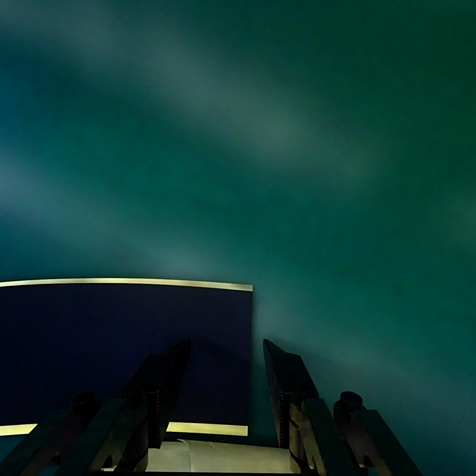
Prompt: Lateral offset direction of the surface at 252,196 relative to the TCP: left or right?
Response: right

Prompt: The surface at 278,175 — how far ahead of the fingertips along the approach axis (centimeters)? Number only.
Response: 3.6

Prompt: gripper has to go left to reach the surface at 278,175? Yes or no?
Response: no

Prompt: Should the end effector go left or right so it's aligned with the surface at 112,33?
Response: left

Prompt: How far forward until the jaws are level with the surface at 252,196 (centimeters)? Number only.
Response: 3.3

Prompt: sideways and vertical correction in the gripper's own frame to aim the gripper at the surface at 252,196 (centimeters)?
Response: right by 1.6 / up by 8.8

